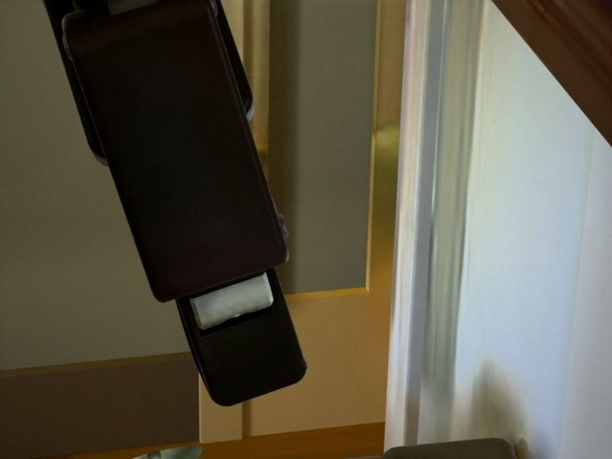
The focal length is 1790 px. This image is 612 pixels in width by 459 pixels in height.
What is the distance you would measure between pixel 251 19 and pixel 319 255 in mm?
341

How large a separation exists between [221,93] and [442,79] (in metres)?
0.901

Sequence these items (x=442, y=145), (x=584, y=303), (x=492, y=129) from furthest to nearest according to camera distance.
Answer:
(x=442, y=145) → (x=492, y=129) → (x=584, y=303)

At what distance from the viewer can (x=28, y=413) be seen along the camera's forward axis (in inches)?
87.85

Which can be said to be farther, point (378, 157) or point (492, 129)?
point (378, 157)

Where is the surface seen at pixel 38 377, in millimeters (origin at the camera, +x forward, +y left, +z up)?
(2209, 329, -182)

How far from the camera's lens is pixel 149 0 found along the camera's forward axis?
322 millimetres

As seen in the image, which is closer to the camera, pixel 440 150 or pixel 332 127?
pixel 440 150

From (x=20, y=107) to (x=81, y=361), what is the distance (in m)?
0.356

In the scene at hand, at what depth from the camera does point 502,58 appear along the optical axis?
3.557 feet

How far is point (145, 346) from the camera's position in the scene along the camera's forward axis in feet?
7.346

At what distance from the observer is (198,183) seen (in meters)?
0.332

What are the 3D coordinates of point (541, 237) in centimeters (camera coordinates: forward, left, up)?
(104.1, -13.7, -0.5)

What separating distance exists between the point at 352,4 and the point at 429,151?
85.2 centimetres

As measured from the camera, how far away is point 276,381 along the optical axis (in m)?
0.387

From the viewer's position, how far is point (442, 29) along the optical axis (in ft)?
3.952

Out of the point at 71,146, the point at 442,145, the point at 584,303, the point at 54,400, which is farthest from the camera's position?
the point at 54,400

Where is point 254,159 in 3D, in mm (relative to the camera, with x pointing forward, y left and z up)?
(332, 10, 13)

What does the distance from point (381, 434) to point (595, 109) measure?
1.641 metres

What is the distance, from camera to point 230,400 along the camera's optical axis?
38.7 centimetres

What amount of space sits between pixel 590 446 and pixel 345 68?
3.852ft

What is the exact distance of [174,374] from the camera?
7.378 ft

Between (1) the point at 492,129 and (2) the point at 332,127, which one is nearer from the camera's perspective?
(1) the point at 492,129
